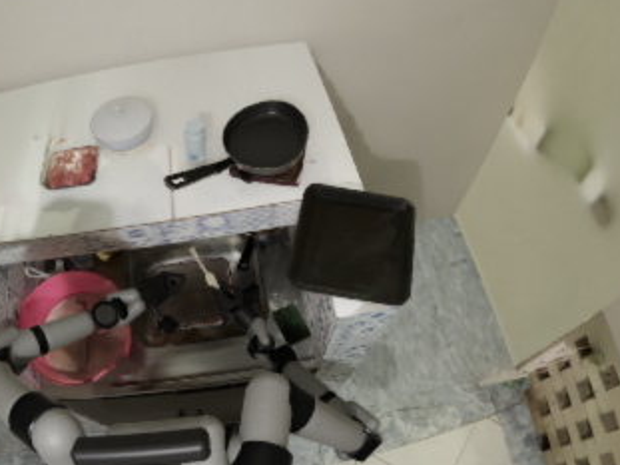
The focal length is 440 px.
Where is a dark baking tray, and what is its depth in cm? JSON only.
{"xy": [371, 258], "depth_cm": 86.5}
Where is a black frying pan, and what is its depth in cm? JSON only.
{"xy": [258, 130], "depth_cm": 103.4}
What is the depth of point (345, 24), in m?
1.274
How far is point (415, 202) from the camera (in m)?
2.174
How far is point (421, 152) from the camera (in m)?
1.847
